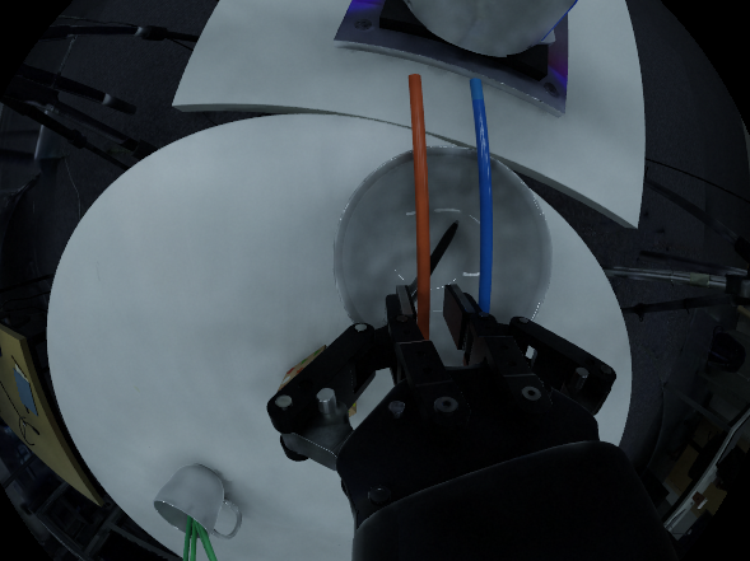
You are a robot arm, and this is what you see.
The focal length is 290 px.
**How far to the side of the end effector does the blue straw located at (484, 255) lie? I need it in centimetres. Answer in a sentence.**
The lateral offset of the blue straw located at (484, 255) from the gripper fingertips is 3.8 centimetres right.

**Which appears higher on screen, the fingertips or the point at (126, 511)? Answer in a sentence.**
In the picture, the fingertips appear higher than the point at (126, 511).

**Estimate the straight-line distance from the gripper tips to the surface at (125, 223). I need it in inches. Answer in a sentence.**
The surface at (125, 223) sits 13.4 inches from the gripper's fingertips.

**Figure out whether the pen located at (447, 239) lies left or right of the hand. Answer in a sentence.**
To grasp the pen located at (447, 239), the jaws have to slide right.

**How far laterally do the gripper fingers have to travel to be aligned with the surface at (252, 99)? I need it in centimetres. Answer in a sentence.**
The lateral offset of the surface at (252, 99) from the gripper fingertips is 14.8 centimetres left.

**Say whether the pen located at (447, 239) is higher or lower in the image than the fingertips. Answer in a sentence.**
In the image, the pen located at (447, 239) appears higher than the fingertips.

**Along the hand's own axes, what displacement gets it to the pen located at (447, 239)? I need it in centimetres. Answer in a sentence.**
The fingertips will meet the pen located at (447, 239) after a gripper-frame move of 3.0 centimetres right, 2.2 centimetres up and 6.6 centimetres forward.

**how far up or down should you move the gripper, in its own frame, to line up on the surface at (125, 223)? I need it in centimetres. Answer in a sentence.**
The TCP, moving up or down in the tool frame to center on the surface at (125, 223), needs to go 4.6 centimetres up.

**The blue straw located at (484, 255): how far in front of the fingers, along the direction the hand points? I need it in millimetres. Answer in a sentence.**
Moving straight along its axis, the tool tip reaches the level of the blue straw located at (484, 255) after 7 millimetres.

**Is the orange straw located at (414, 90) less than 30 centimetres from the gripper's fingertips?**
yes

